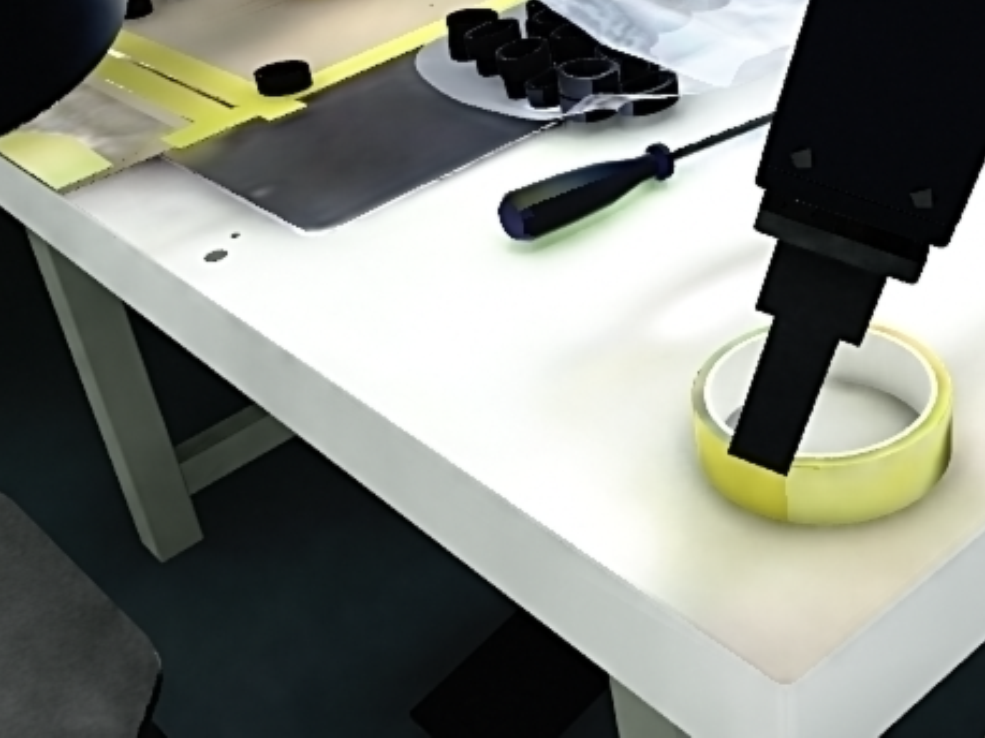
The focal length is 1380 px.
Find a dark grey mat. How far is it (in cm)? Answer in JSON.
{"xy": [363, 140], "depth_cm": 77.9}
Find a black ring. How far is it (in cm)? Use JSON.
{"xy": [273, 78], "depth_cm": 85.4}
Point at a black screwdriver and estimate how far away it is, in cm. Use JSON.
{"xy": [531, 202], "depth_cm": 62.9}
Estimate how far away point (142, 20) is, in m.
1.051
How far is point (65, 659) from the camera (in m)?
0.968
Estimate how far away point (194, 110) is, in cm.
86.3
